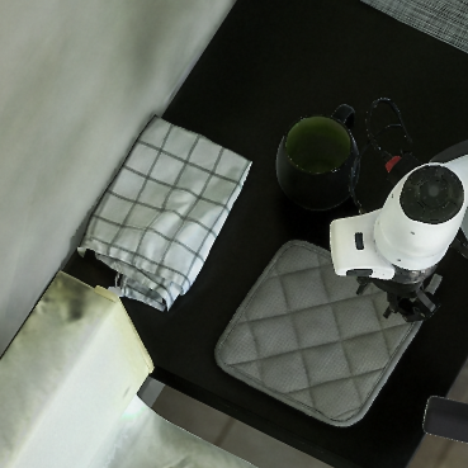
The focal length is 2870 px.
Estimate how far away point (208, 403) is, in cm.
361.0
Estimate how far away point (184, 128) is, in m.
3.65
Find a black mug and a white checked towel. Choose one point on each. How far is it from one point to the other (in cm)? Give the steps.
Black mug: pixel (302, 171), depth: about 354.3 cm
White checked towel: pixel (149, 193), depth: about 362.1 cm
Gap across the image: about 20.0 cm
Depth gap = 362.1 - 354.3 = 7.8 cm
Total distance = sqrt(gap across the image^2 + depth gap^2) = sqrt(20.0^2 + 7.8^2) = 21.5 cm
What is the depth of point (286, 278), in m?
3.59
